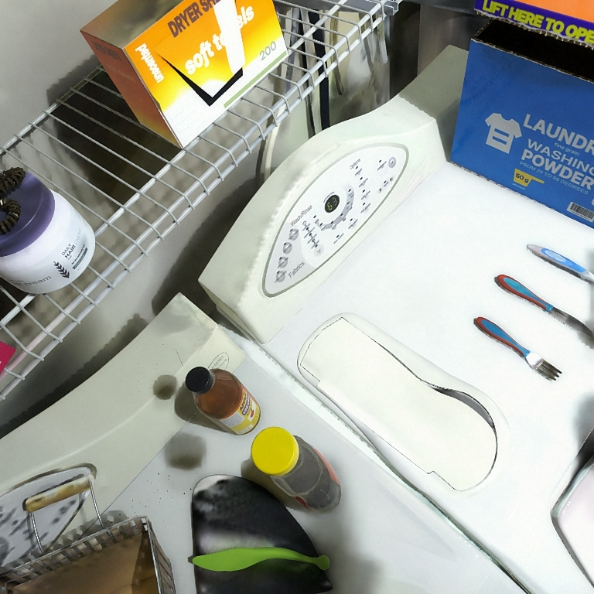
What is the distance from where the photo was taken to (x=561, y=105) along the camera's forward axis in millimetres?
634

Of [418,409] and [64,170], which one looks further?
[64,170]

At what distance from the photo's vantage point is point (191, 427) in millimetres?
716

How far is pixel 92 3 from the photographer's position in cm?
65.3

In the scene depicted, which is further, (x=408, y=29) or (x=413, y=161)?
(x=408, y=29)

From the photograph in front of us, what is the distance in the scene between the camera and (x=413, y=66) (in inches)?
57.71

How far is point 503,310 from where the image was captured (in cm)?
72.0

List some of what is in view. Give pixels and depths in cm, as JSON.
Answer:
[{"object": "brown liquid bottle", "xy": [235, 411], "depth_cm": 60.8}, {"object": "detergent dispenser lid", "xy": [444, 432], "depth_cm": 64.6}, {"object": "green utensil", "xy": [232, 561], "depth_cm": 60.5}, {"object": "orange box", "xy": [153, 49], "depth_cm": 45.4}, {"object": "black rounded triangle", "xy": [222, 506], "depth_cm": 64.6}, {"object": "white tub", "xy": [69, 231], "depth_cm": 45.9}]

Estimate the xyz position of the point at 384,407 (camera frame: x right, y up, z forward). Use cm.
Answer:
(12.6, -15.9, 67.6)

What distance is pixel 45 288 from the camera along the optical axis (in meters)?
0.47

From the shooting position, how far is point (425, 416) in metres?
0.66

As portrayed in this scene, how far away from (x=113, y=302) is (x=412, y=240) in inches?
24.24

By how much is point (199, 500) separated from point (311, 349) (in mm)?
269

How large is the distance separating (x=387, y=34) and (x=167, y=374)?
109.7cm

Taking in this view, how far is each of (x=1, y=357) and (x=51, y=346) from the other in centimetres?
4.6

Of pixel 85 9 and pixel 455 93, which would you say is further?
pixel 455 93

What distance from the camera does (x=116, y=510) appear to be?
0.68 meters

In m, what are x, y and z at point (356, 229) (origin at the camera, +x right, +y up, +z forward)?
(0.103, 0.116, 0.801)
